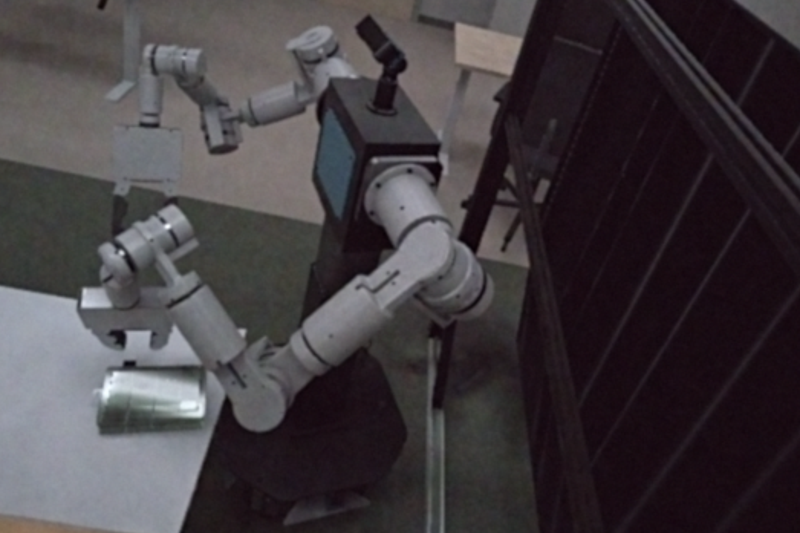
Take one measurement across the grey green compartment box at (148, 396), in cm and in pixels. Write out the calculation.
Actual span ≈ 13.6 cm
Endpoints: (148, 366), (148, 433)
Span in the image = 433 - 366 = 67 px
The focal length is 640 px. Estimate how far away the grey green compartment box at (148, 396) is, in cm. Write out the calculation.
Distance from the camera = focal length × actual span / span in the image = 640 × 13.6 / 67 = 129.9 cm
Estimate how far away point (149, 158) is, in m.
1.538
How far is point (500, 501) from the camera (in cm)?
208.2
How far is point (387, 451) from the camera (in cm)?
184.9
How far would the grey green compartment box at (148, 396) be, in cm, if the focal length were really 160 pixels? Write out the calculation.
Distance from the camera = focal length × actual span / span in the image = 160 × 13.6 / 67 = 32.5 cm
